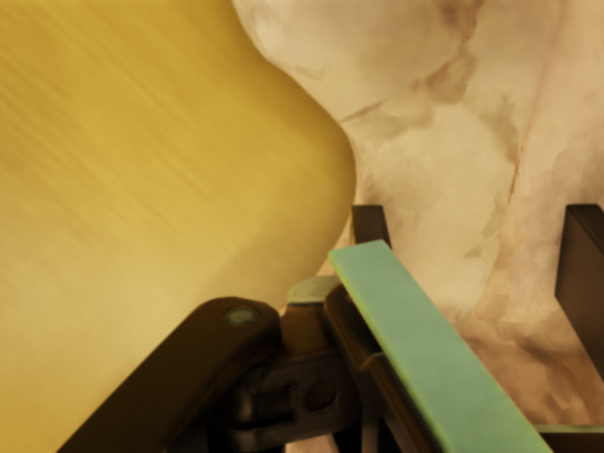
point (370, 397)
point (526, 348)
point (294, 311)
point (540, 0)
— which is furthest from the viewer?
point (526, 348)

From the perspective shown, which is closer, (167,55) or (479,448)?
(479,448)

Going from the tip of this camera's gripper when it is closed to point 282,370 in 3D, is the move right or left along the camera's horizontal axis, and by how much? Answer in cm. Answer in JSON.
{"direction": "left", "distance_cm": 3.9}

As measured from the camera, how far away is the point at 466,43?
15.6cm

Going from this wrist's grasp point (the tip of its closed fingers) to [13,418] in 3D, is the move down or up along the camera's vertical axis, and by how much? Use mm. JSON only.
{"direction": "down", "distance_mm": 50}

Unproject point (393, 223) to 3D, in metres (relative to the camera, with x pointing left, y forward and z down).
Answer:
(-0.019, 0.169, -0.001)

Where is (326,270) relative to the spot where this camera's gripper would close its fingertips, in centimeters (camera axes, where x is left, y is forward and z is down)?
(3.1, 0.3, 0.5)

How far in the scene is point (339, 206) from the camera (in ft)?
0.658

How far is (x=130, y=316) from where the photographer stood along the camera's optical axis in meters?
0.215

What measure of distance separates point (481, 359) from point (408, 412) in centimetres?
8.2

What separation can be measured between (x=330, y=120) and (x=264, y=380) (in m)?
0.087

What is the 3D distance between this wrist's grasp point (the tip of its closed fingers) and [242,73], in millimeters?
65

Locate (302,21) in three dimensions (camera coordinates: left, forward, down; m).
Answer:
(0.000, 0.150, -0.038)

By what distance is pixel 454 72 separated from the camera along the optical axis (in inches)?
6.24

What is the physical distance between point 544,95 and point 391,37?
3.5 cm

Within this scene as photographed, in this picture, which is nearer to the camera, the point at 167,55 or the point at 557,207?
the point at 557,207

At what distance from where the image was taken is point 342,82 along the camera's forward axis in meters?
0.158

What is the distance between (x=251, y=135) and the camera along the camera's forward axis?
19.4cm

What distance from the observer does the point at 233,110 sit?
7.54 inches

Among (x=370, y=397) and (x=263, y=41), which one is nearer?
(x=370, y=397)

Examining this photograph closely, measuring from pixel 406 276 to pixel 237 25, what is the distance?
9.2 centimetres

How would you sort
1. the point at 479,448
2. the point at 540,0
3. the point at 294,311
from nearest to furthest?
1. the point at 479,448
2. the point at 294,311
3. the point at 540,0

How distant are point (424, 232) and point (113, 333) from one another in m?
0.094

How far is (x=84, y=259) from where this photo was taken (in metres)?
0.208

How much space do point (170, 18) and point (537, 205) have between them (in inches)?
3.56

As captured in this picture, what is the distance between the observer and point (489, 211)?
0.552 ft

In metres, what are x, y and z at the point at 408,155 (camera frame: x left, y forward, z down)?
(-0.022, 0.166, -0.014)
